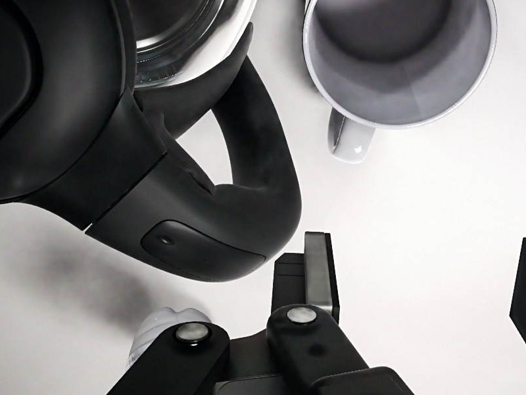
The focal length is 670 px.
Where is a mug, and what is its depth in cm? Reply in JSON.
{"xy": [424, 70], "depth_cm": 37.0}
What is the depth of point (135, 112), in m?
0.199
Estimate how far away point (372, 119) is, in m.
0.323
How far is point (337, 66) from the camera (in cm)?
36.6
